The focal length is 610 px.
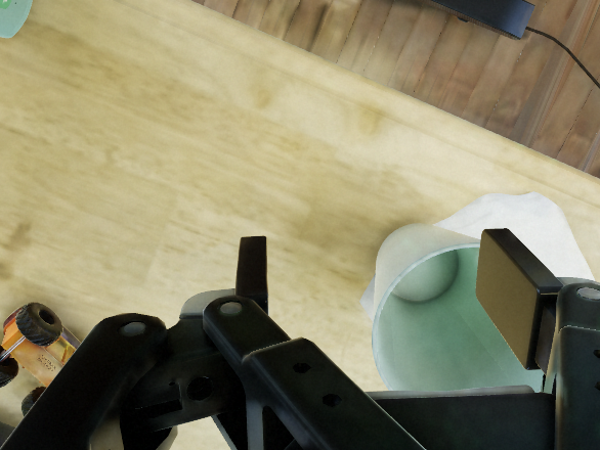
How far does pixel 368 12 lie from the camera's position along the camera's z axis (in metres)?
1.23

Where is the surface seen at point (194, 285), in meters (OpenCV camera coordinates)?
(-0.070, 0.040, 0.399)

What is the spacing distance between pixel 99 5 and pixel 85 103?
5.7 centimetres

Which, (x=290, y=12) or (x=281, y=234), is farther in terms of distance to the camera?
(x=290, y=12)

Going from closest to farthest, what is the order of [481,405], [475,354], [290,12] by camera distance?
1. [481,405]
2. [475,354]
3. [290,12]

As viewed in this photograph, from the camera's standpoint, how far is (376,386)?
42.3 cm

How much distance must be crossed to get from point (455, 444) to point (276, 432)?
30mm

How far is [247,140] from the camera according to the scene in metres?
0.38

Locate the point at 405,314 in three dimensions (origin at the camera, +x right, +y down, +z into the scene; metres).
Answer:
(0.067, 0.057, 0.383)

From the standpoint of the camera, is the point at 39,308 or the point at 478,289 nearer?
the point at 478,289

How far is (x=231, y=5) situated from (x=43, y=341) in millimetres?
993

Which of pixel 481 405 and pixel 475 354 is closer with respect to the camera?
pixel 481 405

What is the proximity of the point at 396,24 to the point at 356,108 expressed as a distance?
3.068 ft

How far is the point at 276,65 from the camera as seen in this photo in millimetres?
370

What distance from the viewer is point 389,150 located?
1.262 ft

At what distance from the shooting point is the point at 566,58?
4.170ft

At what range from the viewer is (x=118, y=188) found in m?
0.38

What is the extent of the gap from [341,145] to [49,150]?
18.0cm

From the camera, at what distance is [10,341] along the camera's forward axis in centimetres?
36.5

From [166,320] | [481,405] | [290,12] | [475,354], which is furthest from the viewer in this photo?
[290,12]

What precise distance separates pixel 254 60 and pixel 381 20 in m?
0.94

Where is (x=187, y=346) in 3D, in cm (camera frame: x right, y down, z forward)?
(-2.2, 2.4, 11.7)

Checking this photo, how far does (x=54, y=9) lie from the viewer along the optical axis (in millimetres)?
354
